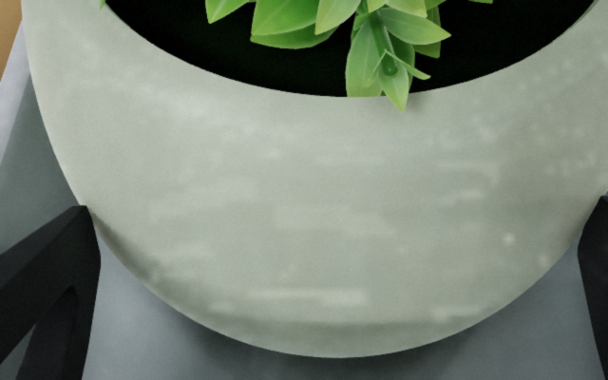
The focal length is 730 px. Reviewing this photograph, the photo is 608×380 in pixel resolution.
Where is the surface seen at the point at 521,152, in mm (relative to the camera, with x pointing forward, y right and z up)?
(97, 29, 5)

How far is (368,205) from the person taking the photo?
0.318ft

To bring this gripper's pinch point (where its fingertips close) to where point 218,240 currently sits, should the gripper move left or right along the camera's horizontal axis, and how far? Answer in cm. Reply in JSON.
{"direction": "left", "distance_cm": 1.9}

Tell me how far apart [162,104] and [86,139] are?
0.068 feet

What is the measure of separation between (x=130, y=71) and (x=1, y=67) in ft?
0.42

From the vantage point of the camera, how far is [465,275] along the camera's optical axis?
11.3 centimetres

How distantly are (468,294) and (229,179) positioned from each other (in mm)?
47

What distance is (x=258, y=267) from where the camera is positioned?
109mm

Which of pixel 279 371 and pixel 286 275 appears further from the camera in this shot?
pixel 279 371

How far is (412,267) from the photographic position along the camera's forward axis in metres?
0.11

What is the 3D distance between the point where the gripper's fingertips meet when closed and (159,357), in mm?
54

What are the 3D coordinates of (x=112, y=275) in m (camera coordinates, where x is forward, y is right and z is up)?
(0.168, -0.044, -0.020)

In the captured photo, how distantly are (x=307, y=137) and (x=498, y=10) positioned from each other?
0.04 metres

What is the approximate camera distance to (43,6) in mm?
104

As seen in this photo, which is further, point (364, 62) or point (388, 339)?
point (388, 339)

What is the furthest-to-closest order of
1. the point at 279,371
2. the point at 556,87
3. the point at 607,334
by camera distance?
1. the point at 279,371
2. the point at 607,334
3. the point at 556,87

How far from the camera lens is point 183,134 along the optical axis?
95 mm

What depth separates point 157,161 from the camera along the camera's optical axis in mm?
101

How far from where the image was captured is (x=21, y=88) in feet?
0.56

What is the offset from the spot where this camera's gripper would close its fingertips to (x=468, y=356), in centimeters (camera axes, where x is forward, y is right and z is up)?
(2.5, 3.0, -2.9)

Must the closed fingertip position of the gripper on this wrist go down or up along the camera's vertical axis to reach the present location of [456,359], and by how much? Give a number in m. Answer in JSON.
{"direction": "down", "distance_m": 0.030}

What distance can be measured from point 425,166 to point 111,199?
0.05m

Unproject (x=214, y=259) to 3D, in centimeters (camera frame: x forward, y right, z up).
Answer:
(11.1, -1.4, -1.1)

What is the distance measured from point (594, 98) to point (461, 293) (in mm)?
37

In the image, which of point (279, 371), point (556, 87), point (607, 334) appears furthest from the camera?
point (279, 371)

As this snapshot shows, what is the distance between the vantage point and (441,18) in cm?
11.4

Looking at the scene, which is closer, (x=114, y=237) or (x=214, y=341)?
(x=114, y=237)
